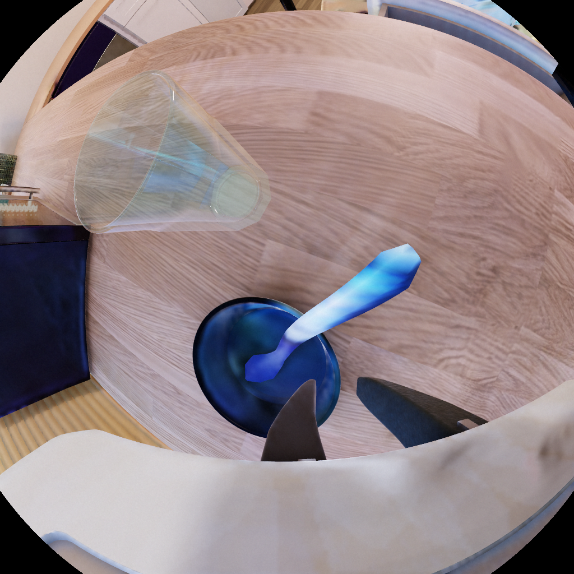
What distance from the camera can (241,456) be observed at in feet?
0.804

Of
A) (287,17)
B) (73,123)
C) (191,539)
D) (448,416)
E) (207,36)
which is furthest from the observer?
(73,123)

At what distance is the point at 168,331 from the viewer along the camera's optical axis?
25.0cm

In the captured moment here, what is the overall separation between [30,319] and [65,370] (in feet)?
0.414

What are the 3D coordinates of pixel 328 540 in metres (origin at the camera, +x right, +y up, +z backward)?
(0.007, -0.040, -0.023)

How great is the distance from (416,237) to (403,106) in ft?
0.386

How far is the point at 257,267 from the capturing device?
0.680ft

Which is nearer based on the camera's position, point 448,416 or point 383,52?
point 448,416

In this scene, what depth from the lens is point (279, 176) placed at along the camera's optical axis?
0.192 metres

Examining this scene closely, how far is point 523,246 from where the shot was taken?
134mm

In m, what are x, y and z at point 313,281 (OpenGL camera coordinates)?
(0.021, 0.004, -0.194)

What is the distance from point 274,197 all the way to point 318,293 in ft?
0.292

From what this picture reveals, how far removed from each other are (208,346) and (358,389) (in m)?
0.126

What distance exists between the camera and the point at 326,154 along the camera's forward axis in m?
0.178

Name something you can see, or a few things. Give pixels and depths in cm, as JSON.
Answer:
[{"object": "clear drinking glass", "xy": [170, 160], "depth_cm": 7.6}, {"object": "blue utensil", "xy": [397, 265], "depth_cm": 10.0}]

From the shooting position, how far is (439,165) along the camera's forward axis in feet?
0.495

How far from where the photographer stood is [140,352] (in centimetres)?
27.3

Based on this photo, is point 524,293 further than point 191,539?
Yes
